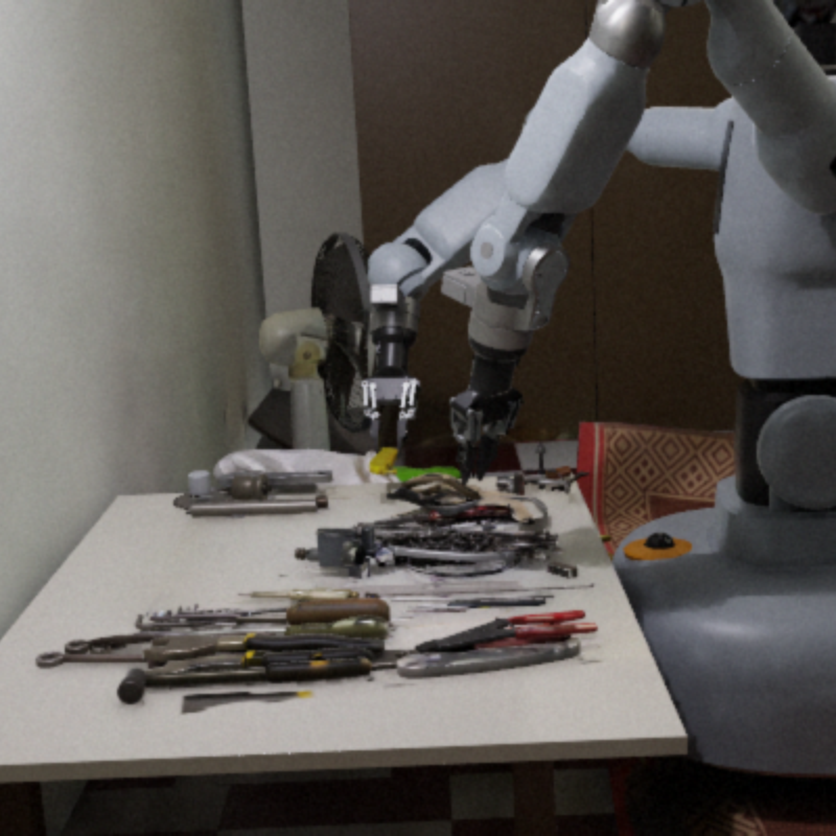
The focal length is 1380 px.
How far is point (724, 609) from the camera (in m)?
1.69
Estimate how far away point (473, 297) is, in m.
1.59
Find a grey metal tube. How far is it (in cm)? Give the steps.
Pixel: (304, 504)
Edges: (190, 511), (317, 506)
Apparent size = sqrt((317 - 190)^2 + (511 - 506)^2) = 127 px
Physical size: about 18.8 cm
Depth = focal length * physical size / apparent size = 1380 * 18.8 / 127 = 204.3 cm
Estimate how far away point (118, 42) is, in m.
2.46
